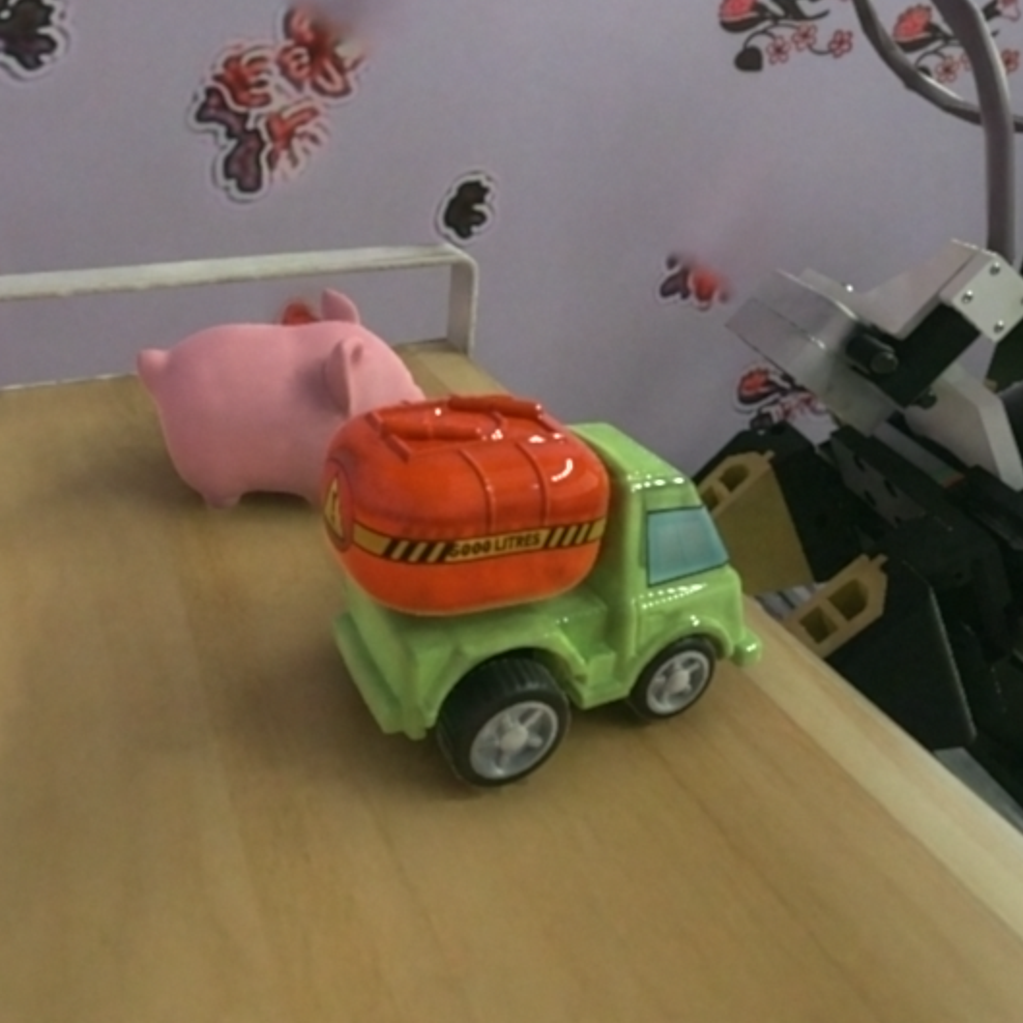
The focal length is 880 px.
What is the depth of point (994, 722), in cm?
51.8
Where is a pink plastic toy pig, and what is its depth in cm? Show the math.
Location: (244, 393)
Edge pixels: (168, 449), (407, 369)
Apparent size = √((407 − 168)² + (449 − 369)²) = 252 px
Physical size ≈ 4.1 cm
Distance = focal length × physical size ÷ apparent size = 880 × 4.1 ÷ 252 = 14.3 cm
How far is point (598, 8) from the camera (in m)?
0.629
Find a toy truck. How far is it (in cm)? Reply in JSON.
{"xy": [451, 509], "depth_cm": 8.5}
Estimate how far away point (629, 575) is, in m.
0.097
